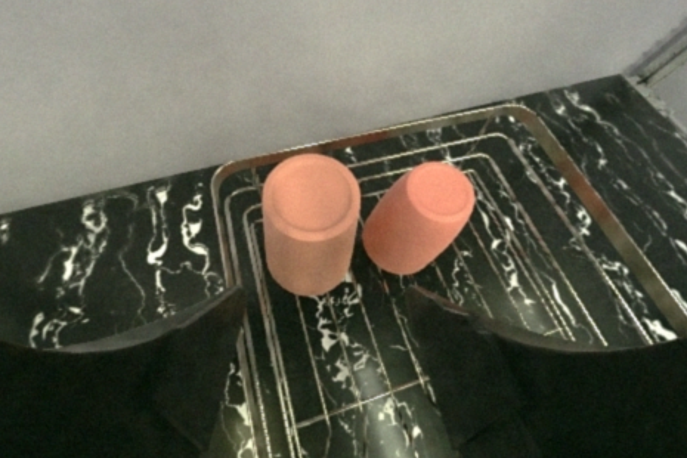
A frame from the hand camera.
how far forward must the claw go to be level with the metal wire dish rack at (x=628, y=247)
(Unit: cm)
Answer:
Something like 6.4 cm.
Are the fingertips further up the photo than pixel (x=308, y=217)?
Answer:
No.
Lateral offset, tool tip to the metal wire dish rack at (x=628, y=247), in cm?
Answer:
Best guess: 24.1 cm right.
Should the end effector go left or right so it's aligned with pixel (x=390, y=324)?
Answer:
right
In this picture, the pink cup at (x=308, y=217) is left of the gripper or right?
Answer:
Hmm, left.
